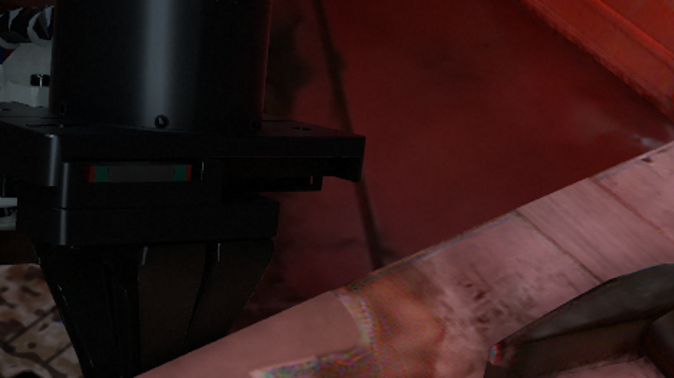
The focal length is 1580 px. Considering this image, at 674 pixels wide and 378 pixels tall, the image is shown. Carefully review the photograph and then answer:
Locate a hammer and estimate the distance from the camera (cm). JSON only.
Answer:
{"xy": [580, 337], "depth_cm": 41.4}

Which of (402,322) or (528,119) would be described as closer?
(402,322)

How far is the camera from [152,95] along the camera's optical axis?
40.0cm

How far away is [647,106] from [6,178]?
55.5 centimetres

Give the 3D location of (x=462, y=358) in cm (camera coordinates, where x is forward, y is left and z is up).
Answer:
(42.5, -3.4, -4.6)

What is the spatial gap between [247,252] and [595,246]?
10.9 cm

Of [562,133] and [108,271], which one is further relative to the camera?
[562,133]

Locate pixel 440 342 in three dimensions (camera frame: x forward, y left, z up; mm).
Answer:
(429, -28, -42)

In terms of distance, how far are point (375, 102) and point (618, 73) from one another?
144 millimetres

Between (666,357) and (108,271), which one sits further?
(108,271)

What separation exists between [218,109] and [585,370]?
0.398 ft

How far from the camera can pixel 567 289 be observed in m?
0.45

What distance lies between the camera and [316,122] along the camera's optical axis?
845 mm

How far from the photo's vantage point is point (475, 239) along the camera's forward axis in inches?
18.13

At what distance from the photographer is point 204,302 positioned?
0.42m

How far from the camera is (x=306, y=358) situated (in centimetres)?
42.1

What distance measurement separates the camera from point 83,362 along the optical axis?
0.45m

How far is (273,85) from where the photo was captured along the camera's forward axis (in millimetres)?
866
